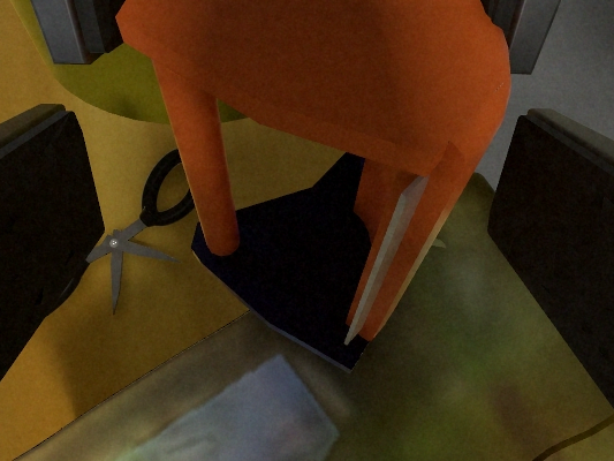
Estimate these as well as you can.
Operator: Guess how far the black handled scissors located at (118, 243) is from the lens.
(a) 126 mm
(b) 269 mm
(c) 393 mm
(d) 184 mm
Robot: (b)
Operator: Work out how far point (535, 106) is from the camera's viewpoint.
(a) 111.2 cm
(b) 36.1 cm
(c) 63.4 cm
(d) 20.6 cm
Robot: (c)
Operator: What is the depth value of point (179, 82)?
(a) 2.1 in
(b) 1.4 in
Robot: (a)
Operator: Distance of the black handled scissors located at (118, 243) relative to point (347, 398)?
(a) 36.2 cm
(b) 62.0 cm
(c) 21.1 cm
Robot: (c)
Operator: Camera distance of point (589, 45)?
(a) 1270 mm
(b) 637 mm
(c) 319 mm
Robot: (b)
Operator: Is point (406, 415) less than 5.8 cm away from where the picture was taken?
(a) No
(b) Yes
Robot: (a)
